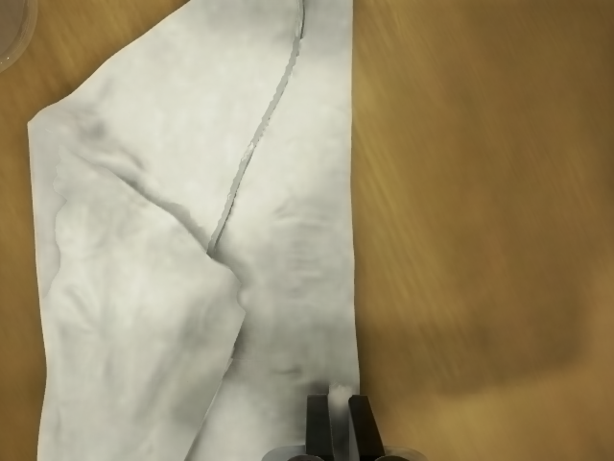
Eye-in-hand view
The point at 184,205 has a depth from the camera of 14.2 cm.
The point at 18,424 has a depth from the camera of 15.7 cm.
The point at 134,130 has a depth from the camera of 14.0 cm.
The point at 308,28 has a depth from the camera of 14.1 cm.
The point at 262,163 has a depth from the camera of 14.6 cm.
